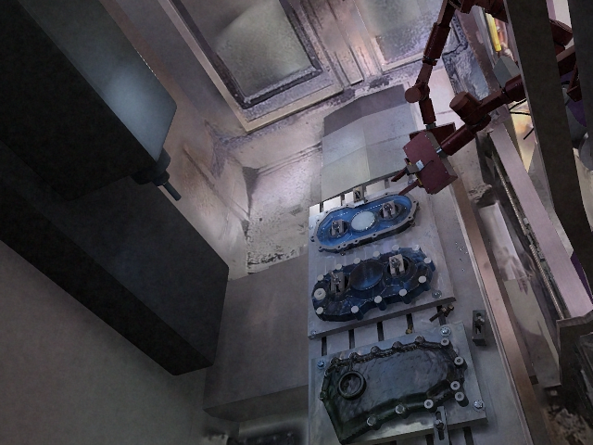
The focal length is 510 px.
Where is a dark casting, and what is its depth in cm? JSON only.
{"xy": [415, 383], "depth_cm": 140.4}
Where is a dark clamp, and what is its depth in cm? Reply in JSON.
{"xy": [482, 339], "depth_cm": 143.6}
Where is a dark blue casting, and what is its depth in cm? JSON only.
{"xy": [361, 279], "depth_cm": 170.9}
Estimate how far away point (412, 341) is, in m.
1.541
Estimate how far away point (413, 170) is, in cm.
144.8
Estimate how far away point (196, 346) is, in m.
1.963
